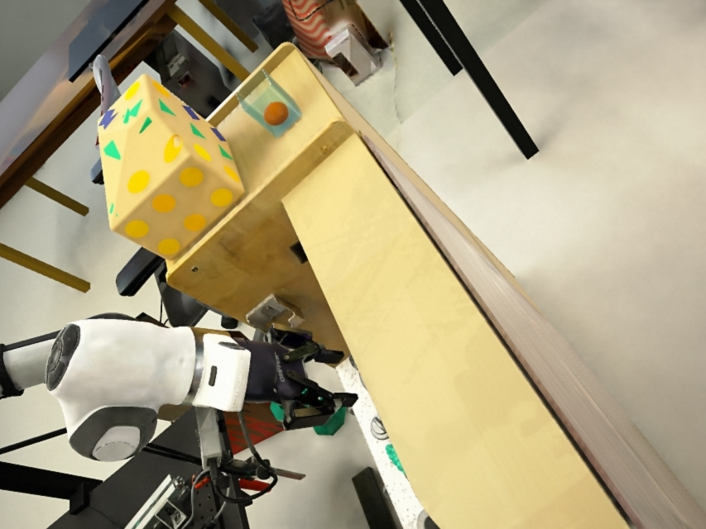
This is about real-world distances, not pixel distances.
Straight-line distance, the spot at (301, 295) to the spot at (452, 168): 1.17 meters.
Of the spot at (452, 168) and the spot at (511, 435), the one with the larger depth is the spot at (452, 168).
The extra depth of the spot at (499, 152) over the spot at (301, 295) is 0.92 meters.
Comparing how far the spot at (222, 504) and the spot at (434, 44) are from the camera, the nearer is the spot at (222, 504).
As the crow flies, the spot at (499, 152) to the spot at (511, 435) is 1.57 meters.
